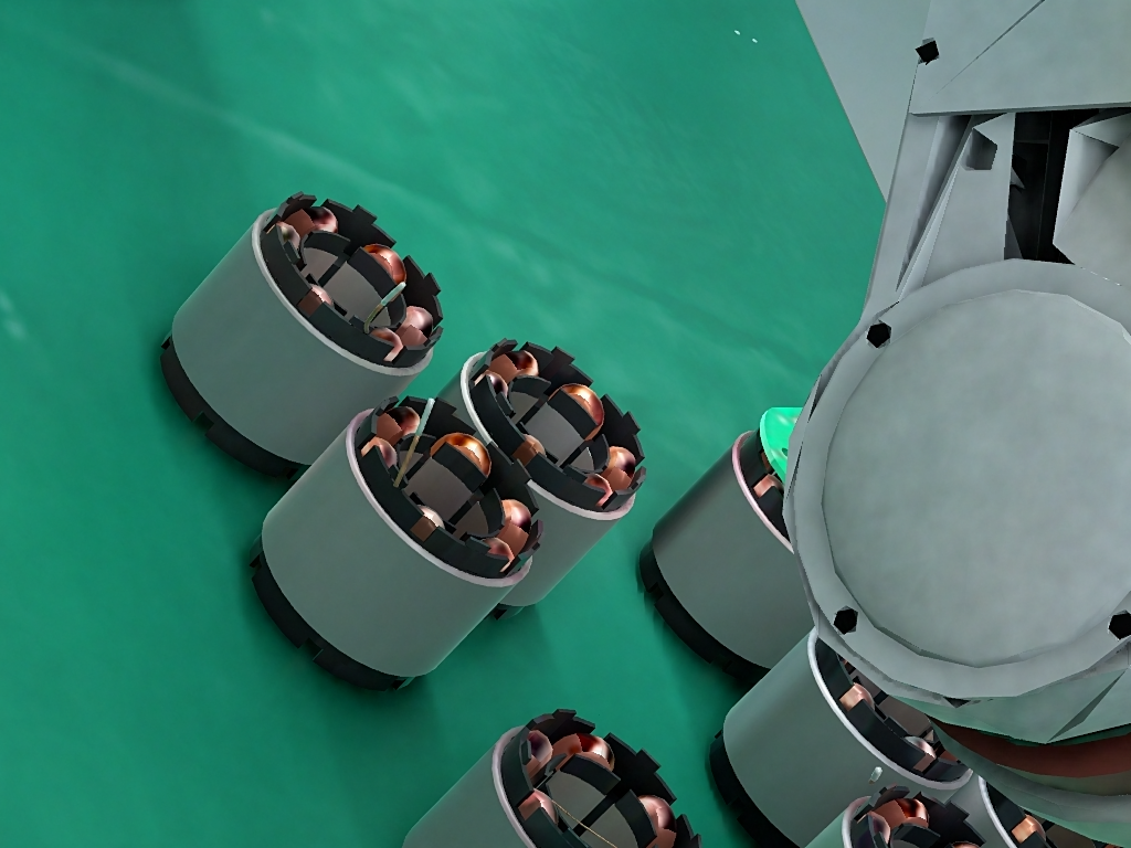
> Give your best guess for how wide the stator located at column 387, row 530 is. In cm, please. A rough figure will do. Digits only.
5
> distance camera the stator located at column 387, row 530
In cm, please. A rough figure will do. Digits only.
81
